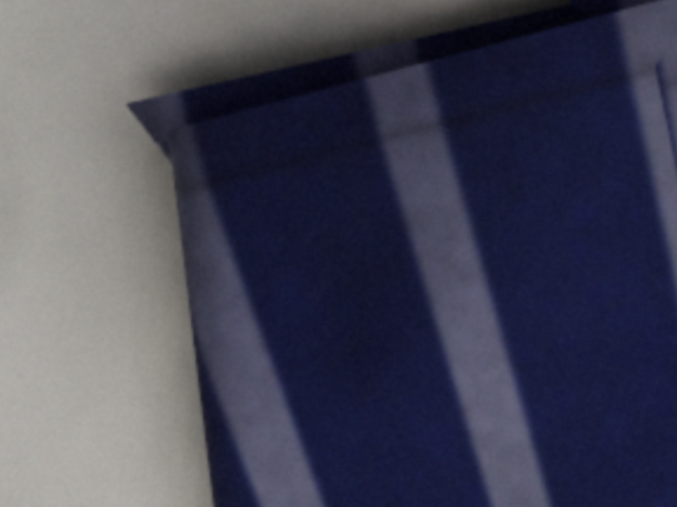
<question>Is the gap between the camera and the spot at pixel (284, 10) smaller than 7 cm?</question>
<answer>nope</answer>
<question>Between the spot at pixel (522, 126) and the spot at pixel (638, 284), how far is it?</question>
<answer>2.2 cm</answer>
<question>So how far away from us is the spot at pixel (522, 126) in this picture?</question>
<answer>15.2 cm</answer>
<question>Depth to the spot at pixel (119, 333), please.</question>
<answer>17.7 cm</answer>
<question>Distance from the spot at pixel (119, 333) to the spot at pixel (406, 503)?</question>
<answer>4.0 cm</answer>
